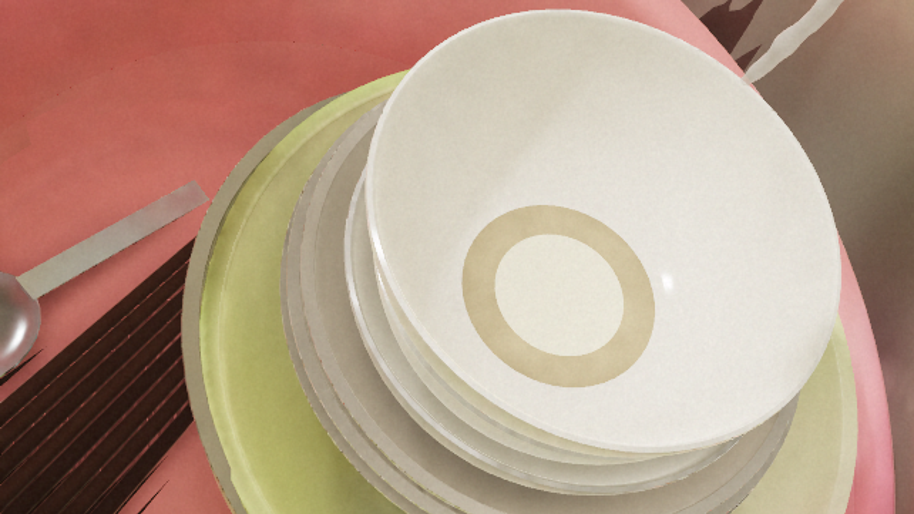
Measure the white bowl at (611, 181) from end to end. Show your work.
Real size ≈ 13.1 cm
Endpoints: (369, 234), (836, 234)
Apparent size = 836 - 369 = 467 px
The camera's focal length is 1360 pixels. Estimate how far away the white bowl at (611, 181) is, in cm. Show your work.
Depth = focal length × real size / apparent size = 1360 × 13.1 / 467 = 38.1 cm
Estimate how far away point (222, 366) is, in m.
0.383
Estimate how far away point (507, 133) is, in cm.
40.2
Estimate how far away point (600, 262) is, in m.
0.410
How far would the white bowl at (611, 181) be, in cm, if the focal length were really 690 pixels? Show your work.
Depth = focal length × real size / apparent size = 690 × 13.1 / 467 = 19.4 cm
